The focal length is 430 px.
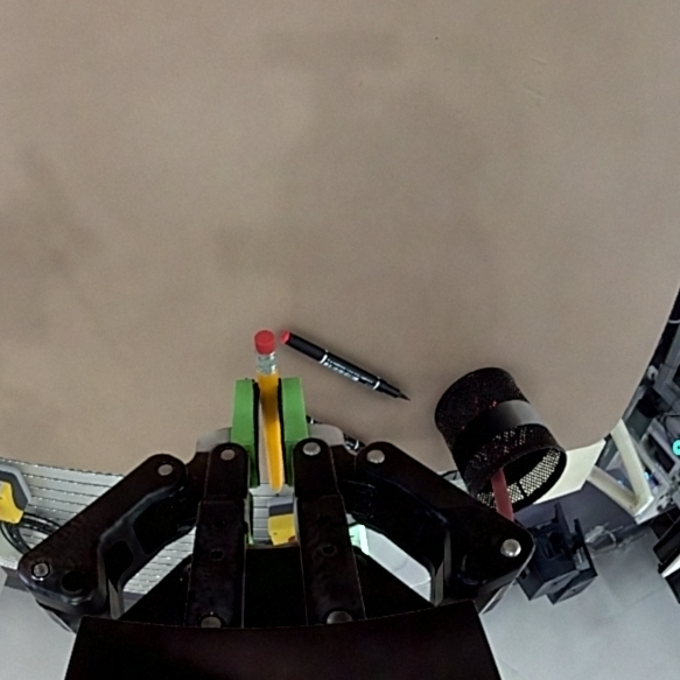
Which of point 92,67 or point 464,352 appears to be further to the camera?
point 464,352

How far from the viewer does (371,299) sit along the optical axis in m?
0.304

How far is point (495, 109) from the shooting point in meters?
0.246

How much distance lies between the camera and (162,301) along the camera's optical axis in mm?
276

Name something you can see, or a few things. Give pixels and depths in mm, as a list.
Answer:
- black mesh pen holder (505, 408): 318 mm
- emergency stop button (9, 500): 482 mm
- marker (292, 340): 299 mm
- pencil (270, 416): 171 mm

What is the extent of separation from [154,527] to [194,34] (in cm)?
24.7

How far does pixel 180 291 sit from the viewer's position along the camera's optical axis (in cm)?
27.4

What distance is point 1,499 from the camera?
18.54 inches

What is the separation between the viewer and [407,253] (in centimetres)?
29.0

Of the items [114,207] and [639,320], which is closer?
[114,207]

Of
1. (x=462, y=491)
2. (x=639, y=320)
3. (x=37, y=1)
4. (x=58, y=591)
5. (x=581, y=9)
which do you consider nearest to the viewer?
(x=58, y=591)

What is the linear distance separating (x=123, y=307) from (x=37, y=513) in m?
0.591

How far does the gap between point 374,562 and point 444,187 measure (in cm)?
24.0

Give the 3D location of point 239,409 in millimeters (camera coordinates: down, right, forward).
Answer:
(25, -34, 145)

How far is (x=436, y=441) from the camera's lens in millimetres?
401

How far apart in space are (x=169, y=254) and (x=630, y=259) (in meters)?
0.392

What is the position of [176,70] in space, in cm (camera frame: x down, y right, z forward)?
(-15.5, -8.9, 19.9)

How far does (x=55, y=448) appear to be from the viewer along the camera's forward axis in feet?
1.098
